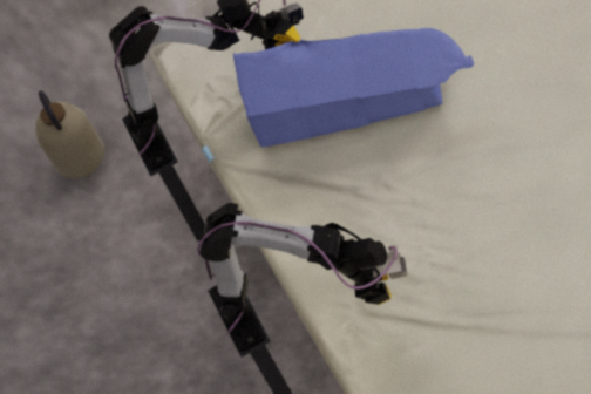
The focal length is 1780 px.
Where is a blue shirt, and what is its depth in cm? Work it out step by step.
Location: (355, 94)
Opposite edges: (242, 101), (464, 55)
Span in the image = √((464 − 242)² + (101 − 55)²) = 227 px
Real span ≈ 57.2 cm
Depth = focal length × real span / span in the image = 1780 × 57.2 / 227 = 448.5 cm
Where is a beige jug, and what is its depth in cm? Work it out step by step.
Location: (87, 150)
Opposite edges: (41, 148), (87, 117)
Span in the image = √((87 − 41)² + (148 − 117)²) = 55 px
Real span ≈ 16.1 cm
Depth = focal length × real span / span in the image = 1780 × 16.1 / 55 = 521.1 cm
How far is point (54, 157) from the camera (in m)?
5.214
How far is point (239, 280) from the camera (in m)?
4.202
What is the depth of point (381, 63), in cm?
448.0
